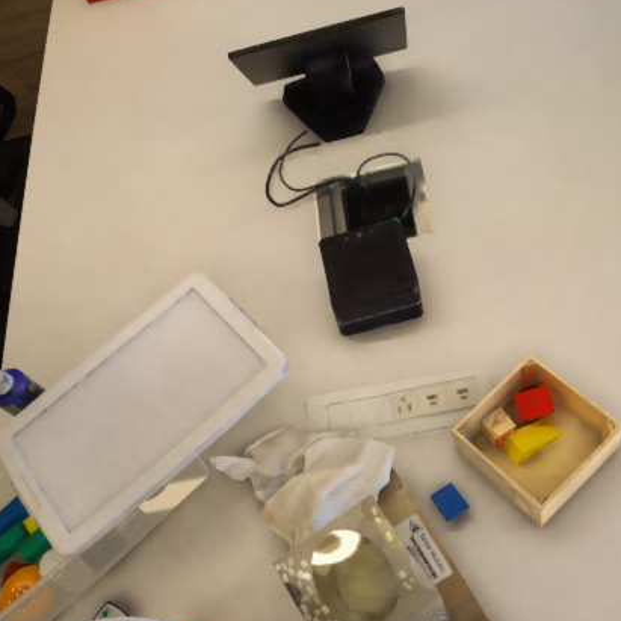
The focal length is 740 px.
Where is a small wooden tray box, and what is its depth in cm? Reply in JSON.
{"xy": [588, 422], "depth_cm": 85.3}
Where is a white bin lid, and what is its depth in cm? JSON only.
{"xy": [183, 383], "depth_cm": 88.1}
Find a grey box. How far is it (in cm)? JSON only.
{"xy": [339, 585], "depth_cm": 65.6}
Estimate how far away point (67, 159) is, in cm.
130.5
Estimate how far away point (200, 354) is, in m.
0.89
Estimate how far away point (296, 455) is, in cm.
90.1
